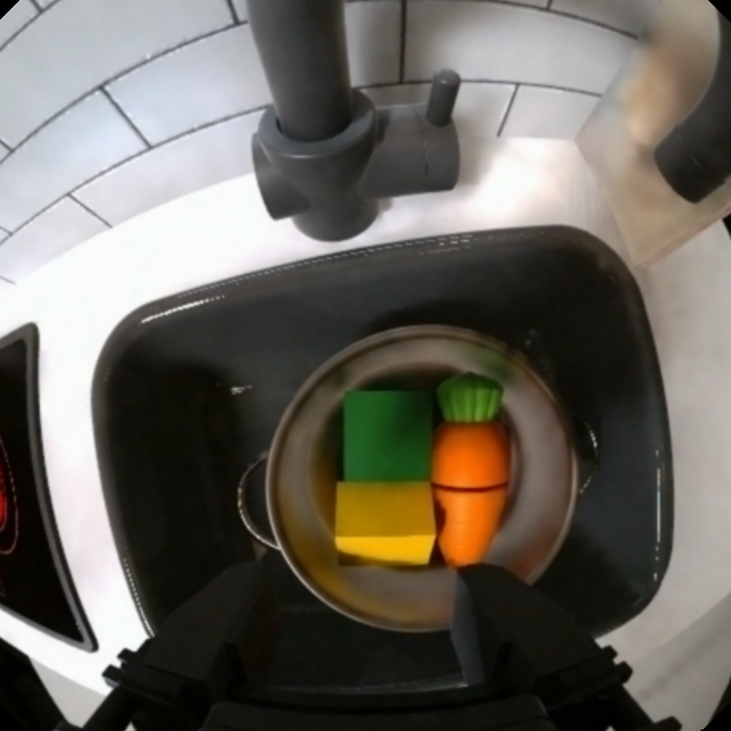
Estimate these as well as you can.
The faucet at pixel (328, 201) or the green block at pixel (390, 417): which one is nearer the camera? Reply in plain English. Closer: the faucet
How much larger is the depth of point (371, 339) than that of the tap spout at pixel (309, 64)? Reply in plain English. 7.1 cm farther.
Checking: how far is point (100, 323) from my camera right now? Reply in plain English. 12.6 cm.
How far away does the yellow block at pixel (402, 537) sit from the point where this was shot? Reply in plain English. 12.3 cm from the camera.
what depth is point (506, 469) at
Reply in plain English. Point (506, 469) sits about 13.1 cm away.
From the camera, how far is the tap lever at pixel (436, 129)? Reply in plain English. Its depth is about 8.4 cm.
How far is point (707, 278) from where the picture was taken? Reply in plain English. 11.4 cm, roughly.
